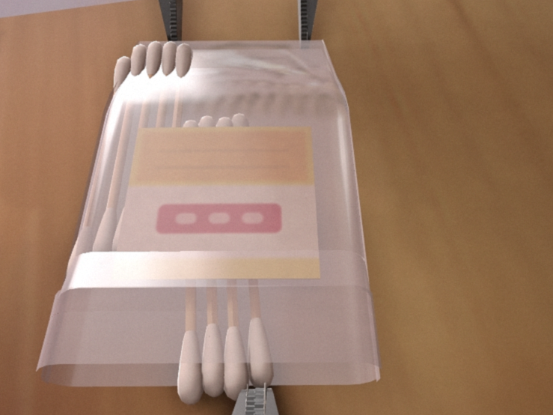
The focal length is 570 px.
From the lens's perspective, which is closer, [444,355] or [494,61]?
[444,355]

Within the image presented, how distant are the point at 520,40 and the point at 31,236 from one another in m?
0.143

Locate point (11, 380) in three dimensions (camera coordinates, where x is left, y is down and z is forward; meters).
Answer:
(0.050, 0.033, 0.109)

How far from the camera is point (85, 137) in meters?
0.146

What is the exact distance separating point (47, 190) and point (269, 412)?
0.077m

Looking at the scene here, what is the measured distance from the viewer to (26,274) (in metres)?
0.122

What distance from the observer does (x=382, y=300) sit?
11.9 cm

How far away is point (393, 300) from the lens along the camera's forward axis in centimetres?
11.9

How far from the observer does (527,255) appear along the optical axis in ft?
0.411

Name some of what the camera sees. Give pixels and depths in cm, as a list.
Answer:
- clear bag [182, 260]: 11.3 cm

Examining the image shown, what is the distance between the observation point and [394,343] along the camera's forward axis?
11.3 cm

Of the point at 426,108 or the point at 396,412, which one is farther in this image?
the point at 426,108

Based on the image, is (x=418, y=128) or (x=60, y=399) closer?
(x=60, y=399)

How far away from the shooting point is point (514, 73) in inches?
6.30

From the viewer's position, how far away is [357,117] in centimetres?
15.0

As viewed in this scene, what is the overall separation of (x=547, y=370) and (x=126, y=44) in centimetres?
13.6

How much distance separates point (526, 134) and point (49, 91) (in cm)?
12.6

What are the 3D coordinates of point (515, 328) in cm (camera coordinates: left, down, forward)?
(-4.8, 2.4, 11.5)
